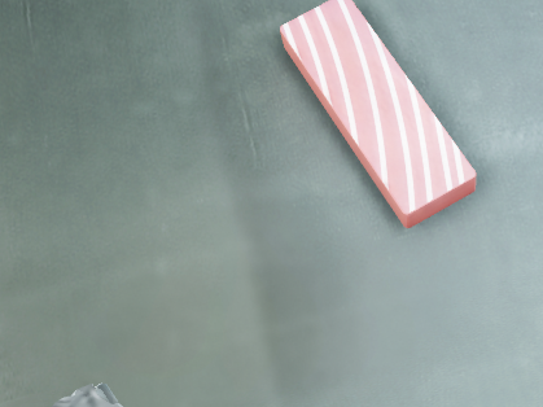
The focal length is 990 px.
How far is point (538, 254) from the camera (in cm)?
28.7
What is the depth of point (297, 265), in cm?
28.6
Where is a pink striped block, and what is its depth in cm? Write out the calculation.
Location: (427, 183)
Endpoints: (341, 133), (413, 84)
Size in pixels = √((413 - 341)² + (133 - 84)²) = 87 px
Real size ≈ 2.6 cm
Distance = focal length × real size / size in pixels = 990 × 2.6 / 87 = 29.6 cm
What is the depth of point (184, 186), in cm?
29.6
